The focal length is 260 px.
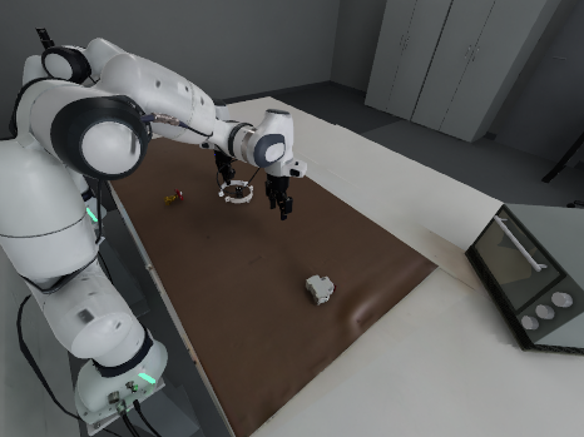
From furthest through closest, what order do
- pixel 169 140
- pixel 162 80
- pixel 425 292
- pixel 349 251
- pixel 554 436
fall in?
pixel 169 140 → pixel 349 251 → pixel 425 292 → pixel 554 436 → pixel 162 80

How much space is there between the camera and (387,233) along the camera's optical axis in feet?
3.346

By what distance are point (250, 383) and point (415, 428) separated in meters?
0.382

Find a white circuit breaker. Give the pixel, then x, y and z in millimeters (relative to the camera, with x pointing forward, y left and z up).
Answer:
(312,283), at (779, -64, -202)

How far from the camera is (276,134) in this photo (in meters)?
0.684

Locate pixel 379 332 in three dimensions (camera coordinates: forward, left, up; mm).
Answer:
(715, -246, -324)

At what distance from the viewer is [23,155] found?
32.3 centimetres

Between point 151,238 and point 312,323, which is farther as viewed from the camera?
point 151,238

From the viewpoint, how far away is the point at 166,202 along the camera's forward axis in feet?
3.543

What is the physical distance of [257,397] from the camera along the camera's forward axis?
57.7 cm

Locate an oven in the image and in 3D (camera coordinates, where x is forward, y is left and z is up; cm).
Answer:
(565,274), at (60.0, -63.5, -13.3)

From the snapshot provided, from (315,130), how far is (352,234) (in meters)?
1.025

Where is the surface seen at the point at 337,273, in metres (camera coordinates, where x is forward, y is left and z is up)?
(0.861, -0.155, -0.189)

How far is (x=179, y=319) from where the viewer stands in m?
0.712

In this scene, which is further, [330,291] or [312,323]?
[330,291]

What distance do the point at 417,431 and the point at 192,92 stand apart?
2.702ft

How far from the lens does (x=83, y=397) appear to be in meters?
0.583

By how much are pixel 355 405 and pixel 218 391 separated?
320 mm

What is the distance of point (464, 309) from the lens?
0.782 metres
